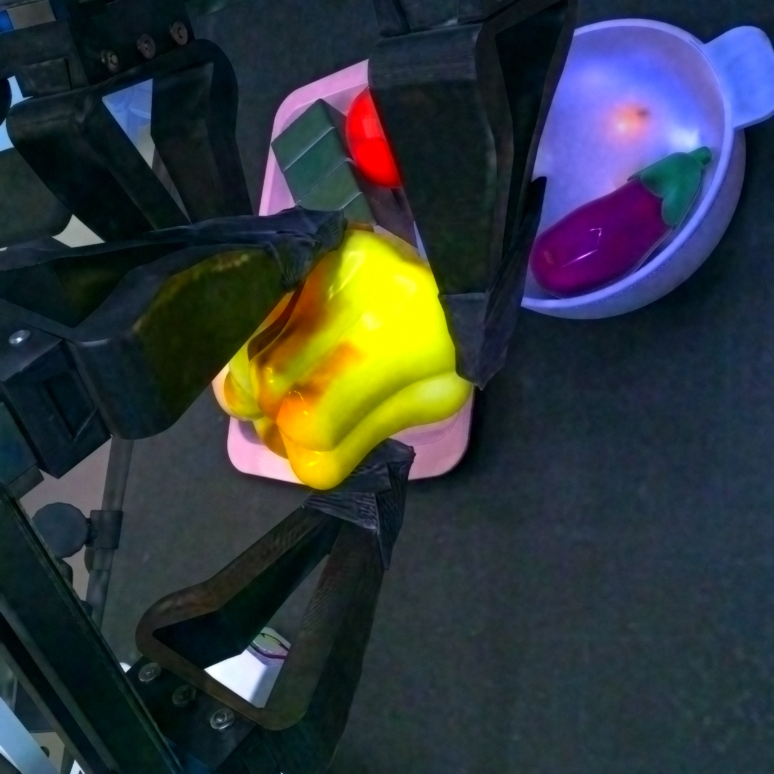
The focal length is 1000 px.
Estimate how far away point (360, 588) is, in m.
0.23
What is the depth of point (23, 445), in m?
0.15
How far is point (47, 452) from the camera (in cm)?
15.3
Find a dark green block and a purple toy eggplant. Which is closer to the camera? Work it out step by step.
Dark green block: at (323, 113), depth ≈ 50.2 cm
Purple toy eggplant: at (604, 236), depth ≈ 39.1 cm
Comparison: 39.1 < 50.2
Closer: purple toy eggplant
